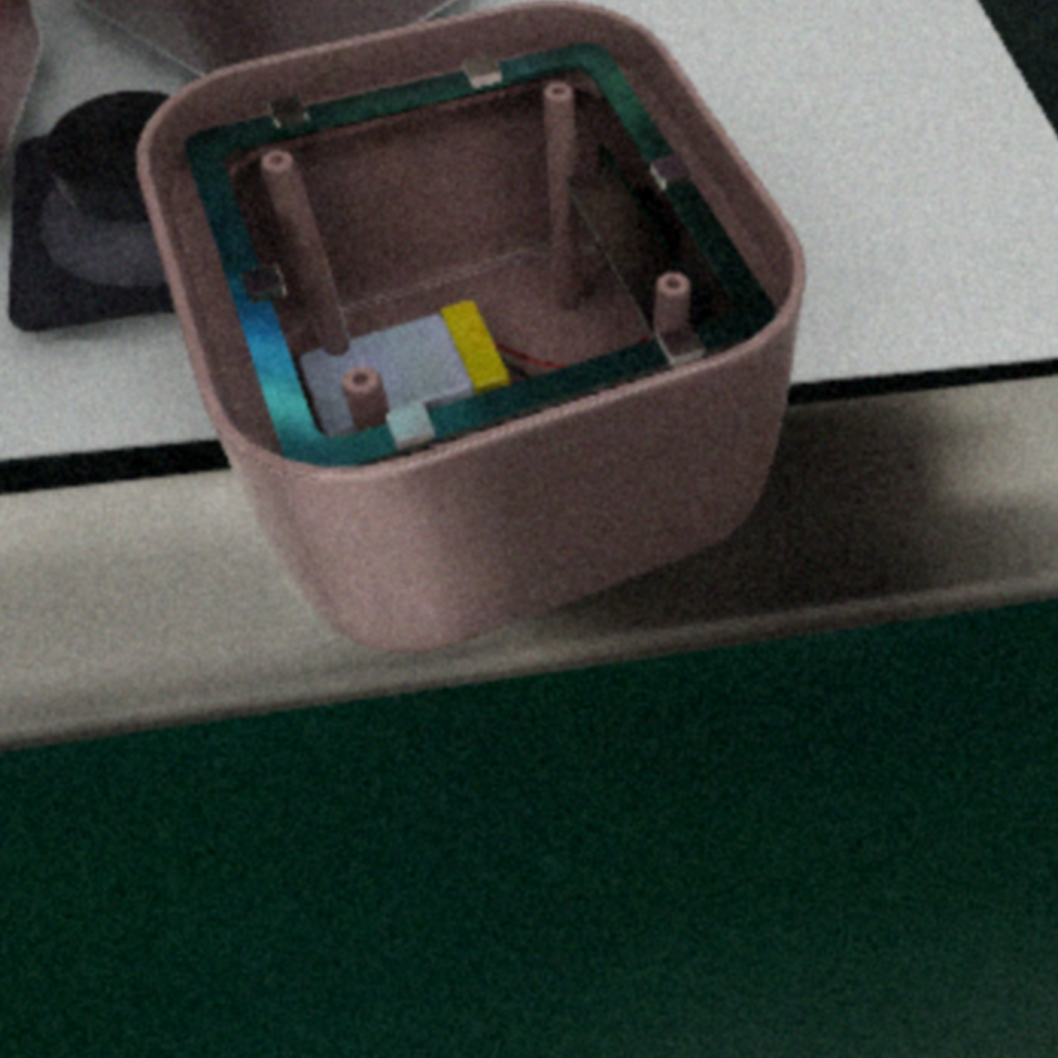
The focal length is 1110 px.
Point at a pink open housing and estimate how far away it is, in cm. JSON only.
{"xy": [530, 190], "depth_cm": 21.7}
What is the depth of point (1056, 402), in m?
0.218
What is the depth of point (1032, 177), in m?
0.253
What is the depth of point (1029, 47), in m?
0.282
